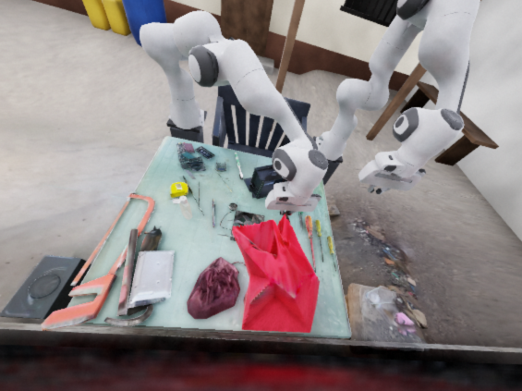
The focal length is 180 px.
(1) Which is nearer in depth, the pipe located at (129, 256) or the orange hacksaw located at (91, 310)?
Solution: The orange hacksaw
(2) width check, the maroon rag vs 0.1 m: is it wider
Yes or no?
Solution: Yes
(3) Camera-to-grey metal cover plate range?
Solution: 0.592 m
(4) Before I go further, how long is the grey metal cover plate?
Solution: 0.158 m
